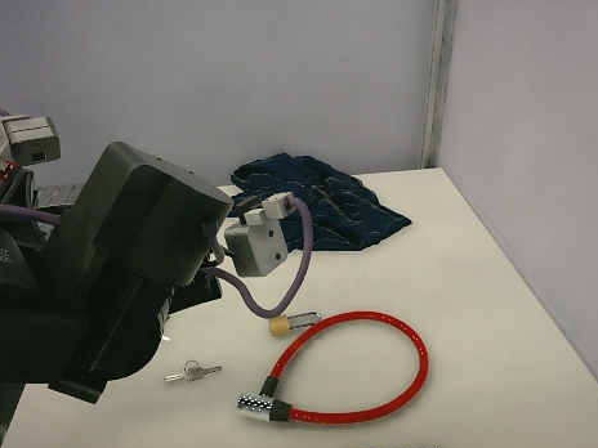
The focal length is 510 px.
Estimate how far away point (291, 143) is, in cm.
107.2
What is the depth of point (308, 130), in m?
1.063
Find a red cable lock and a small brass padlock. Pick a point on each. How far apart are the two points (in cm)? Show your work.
Red cable lock: at (275, 410), depth: about 57.7 cm
Small brass padlock: at (279, 323), depth: about 70.0 cm
Gap across the image: about 7.7 cm
Depth gap = 70.0 - 57.7 = 12.3 cm
Straight-line distance = sqrt(gap across the image^2 + depth gap^2) = sqrt(7.7^2 + 12.3^2) = 14.5 cm
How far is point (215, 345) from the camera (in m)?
0.685
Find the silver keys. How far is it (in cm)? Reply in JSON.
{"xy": [191, 375], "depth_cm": 64.2}
